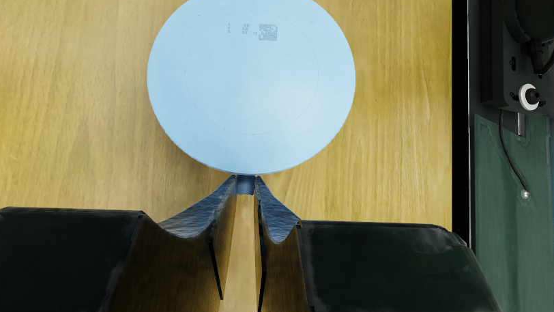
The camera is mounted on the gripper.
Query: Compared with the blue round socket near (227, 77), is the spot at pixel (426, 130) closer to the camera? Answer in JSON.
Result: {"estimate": false}
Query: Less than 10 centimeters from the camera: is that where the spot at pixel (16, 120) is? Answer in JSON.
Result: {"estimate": false}
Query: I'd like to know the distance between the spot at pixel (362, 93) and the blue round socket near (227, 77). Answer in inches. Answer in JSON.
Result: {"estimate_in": 6.1}
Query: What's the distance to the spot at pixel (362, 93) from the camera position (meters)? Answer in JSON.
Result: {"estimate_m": 0.248}
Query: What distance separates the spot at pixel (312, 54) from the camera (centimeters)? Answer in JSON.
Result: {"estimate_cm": 13.9}
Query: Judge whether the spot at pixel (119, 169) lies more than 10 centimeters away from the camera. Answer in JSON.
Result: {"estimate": true}
